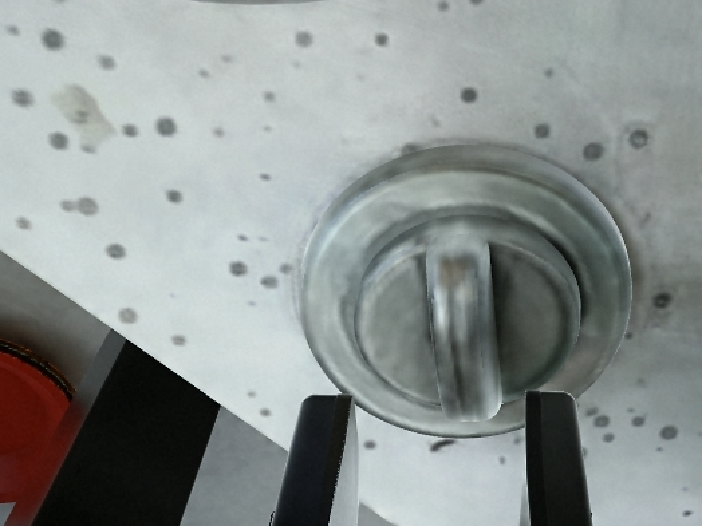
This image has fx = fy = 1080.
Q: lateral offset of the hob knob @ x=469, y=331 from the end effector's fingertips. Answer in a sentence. The side-to-side move that centers the gripper on the hob knob @ x=469, y=331 is 0.4 centimeters right.
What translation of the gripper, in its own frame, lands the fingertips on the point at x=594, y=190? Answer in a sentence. The TCP reaches the point at x=594, y=190 after a tool-frame translation of 2.3 centimeters right, 2.2 centimeters up and 3.6 centimeters forward.
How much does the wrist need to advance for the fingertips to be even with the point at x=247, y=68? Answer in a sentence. Only counting the approach direction, the point at x=247, y=68 is forward of the fingertip plane by 3.6 centimeters.
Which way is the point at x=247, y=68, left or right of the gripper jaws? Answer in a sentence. Compared with the jaws, the point at x=247, y=68 is off to the left.
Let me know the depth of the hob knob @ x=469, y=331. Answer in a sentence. The hob knob @ x=469, y=331 appears at a camera distance of 15.5 centimeters.
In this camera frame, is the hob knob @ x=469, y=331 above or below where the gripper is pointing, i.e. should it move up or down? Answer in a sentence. The gripper, to aim squarely at the hob knob @ x=469, y=331, must move in the image up.
